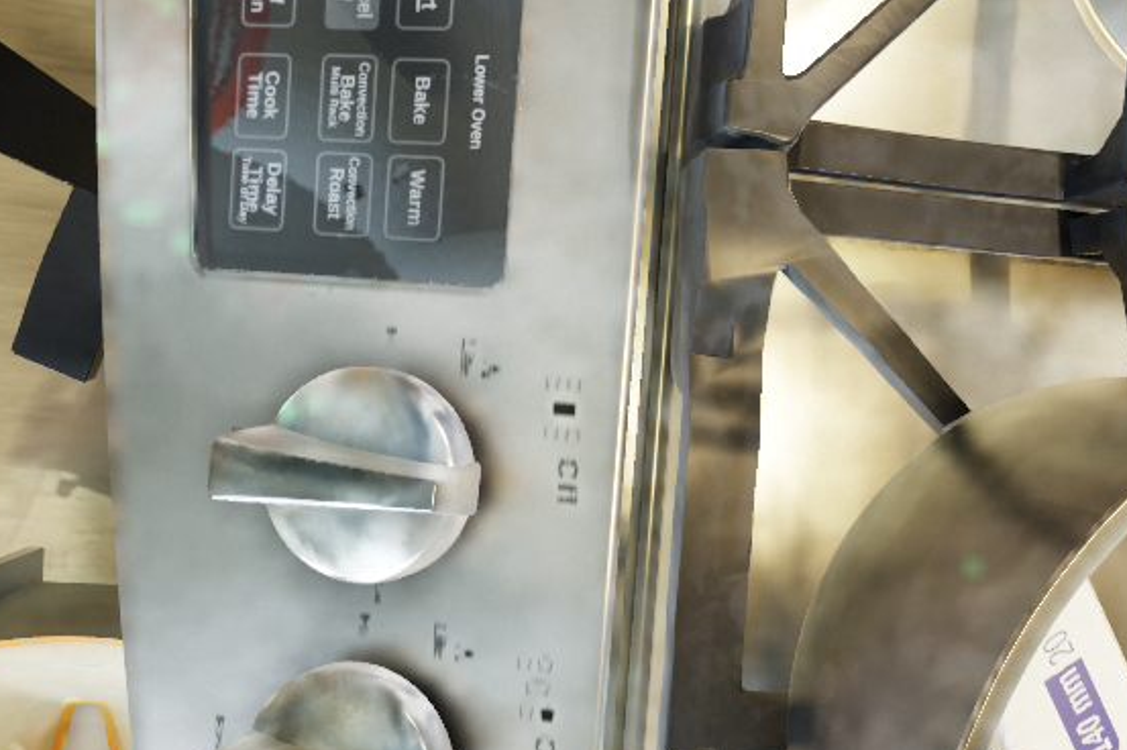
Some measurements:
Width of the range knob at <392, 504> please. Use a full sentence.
A gripper closing on the range knob at <392, 504> needs an opening of about 5.1 centimetres.
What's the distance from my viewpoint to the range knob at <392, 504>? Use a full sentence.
From the viewpoint of this photo, the range knob at <392, 504> is 22.1 centimetres away.
